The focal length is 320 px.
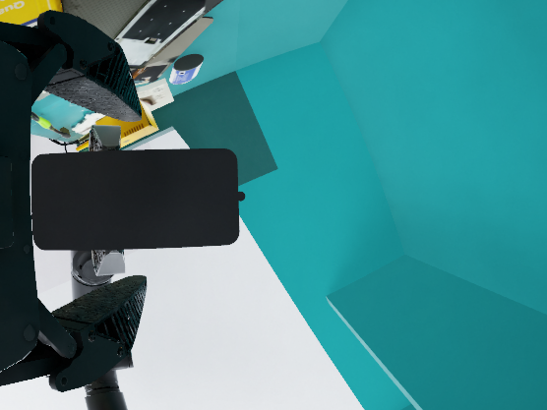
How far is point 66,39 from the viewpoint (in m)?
0.09

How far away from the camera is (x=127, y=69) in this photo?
14.2 cm

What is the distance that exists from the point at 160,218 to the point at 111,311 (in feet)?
0.34

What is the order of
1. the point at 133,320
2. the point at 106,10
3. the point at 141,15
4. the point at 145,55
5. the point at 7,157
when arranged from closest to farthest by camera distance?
the point at 7,157
the point at 133,320
the point at 106,10
the point at 141,15
the point at 145,55

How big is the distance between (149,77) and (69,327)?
39.0cm

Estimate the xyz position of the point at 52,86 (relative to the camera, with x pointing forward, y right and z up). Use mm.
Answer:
(107, -93, 50)

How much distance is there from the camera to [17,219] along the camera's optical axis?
6.2cm

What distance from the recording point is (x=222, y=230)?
232 mm

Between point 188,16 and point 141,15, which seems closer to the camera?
point 141,15

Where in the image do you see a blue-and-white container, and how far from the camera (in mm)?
[181,76], 418 mm

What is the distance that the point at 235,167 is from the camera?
0.769ft

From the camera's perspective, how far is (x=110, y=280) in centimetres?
48.9

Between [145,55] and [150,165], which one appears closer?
[150,165]

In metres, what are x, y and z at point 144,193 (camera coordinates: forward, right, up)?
(0.215, -0.091, 0.008)

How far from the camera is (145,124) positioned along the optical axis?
464 mm

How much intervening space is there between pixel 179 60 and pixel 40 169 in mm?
270

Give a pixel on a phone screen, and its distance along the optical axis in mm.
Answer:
[158,206], 219 mm

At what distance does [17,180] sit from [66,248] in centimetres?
16.6

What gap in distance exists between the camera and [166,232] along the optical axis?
0.22 metres
